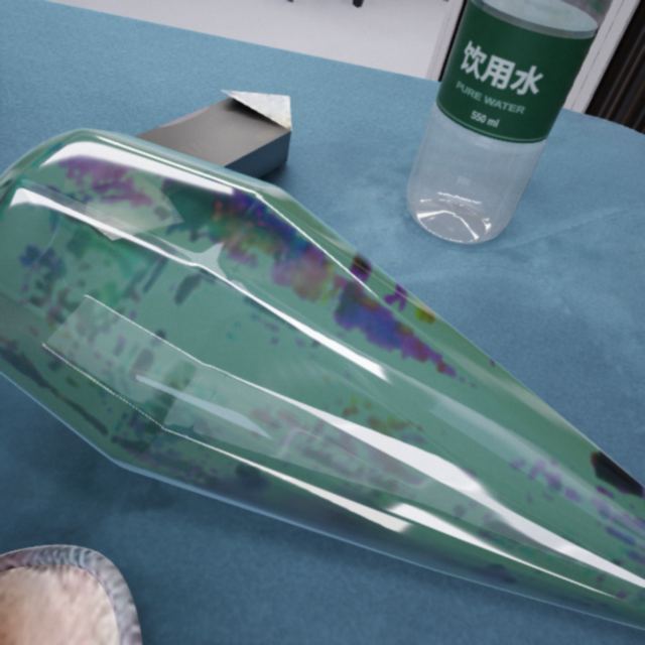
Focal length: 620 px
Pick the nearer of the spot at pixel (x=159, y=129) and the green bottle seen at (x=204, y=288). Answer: the green bottle seen at (x=204, y=288)
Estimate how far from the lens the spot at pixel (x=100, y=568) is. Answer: 15.5 centimeters
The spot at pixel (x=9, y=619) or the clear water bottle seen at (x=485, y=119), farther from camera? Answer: the clear water bottle seen at (x=485, y=119)
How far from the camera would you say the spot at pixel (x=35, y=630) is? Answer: 16.4 centimeters
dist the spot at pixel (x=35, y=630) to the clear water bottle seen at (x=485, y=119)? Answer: 27.5 centimeters
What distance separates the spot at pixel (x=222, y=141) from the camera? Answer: 30.9 centimeters
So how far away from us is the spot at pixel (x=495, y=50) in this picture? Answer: 28.4 centimeters
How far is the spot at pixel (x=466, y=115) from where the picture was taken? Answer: 30.7 centimeters
